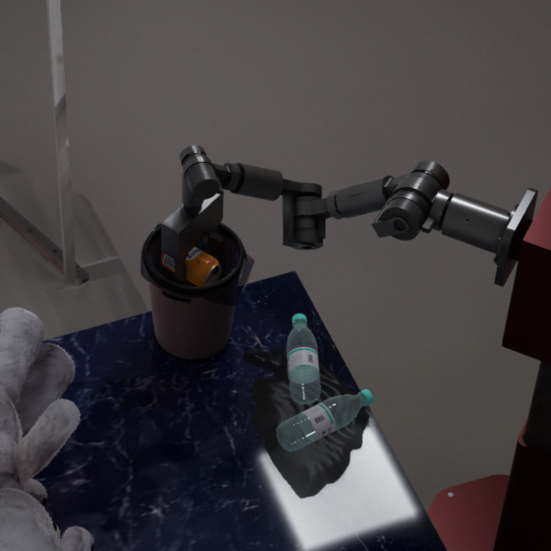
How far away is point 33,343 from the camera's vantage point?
3.695 meters

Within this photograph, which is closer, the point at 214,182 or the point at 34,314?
the point at 214,182

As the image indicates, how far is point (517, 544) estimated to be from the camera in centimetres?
387.9

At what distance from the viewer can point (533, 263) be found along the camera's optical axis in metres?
3.266

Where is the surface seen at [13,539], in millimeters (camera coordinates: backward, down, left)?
(-3348, 474, 471)

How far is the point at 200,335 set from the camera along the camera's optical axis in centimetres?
380.0

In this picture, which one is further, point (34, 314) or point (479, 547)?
point (479, 547)

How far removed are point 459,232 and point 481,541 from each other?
103.1cm

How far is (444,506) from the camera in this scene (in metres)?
4.196

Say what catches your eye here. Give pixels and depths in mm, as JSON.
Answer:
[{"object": "clear water bottle", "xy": [325, 415], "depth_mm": 3696}]

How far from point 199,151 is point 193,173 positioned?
58 mm

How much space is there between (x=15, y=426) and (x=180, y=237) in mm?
479

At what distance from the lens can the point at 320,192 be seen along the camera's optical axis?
364.3 cm

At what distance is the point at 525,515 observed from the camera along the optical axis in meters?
3.799

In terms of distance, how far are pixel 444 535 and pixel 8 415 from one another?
112.0cm

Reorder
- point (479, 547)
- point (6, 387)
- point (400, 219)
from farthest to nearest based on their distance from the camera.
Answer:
1. point (479, 547)
2. point (6, 387)
3. point (400, 219)

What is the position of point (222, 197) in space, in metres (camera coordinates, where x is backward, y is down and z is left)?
(-3.681, -0.154, 0.105)

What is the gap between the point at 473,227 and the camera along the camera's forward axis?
3347 mm
